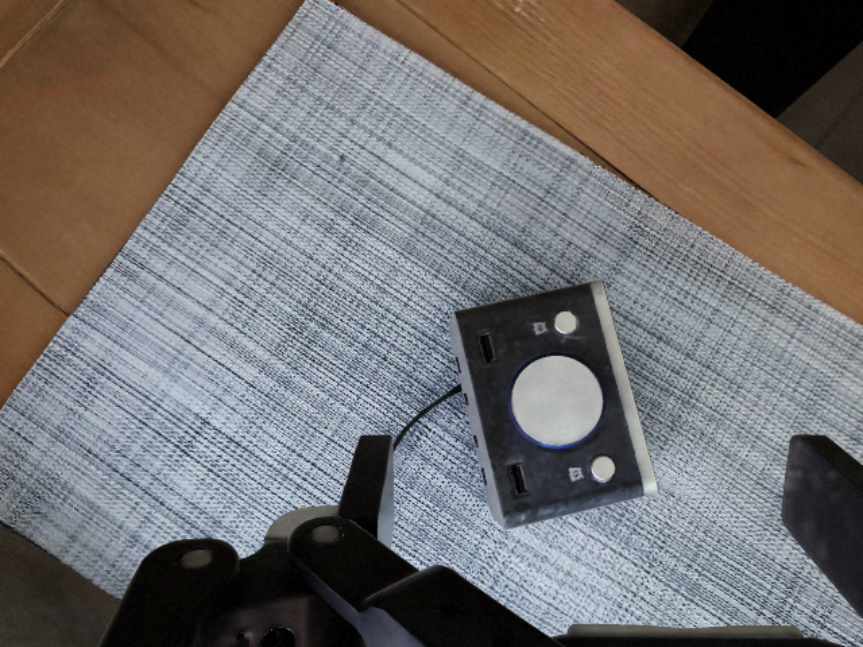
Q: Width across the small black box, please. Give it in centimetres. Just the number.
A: 7.8
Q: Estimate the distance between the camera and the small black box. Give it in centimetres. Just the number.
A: 30.6
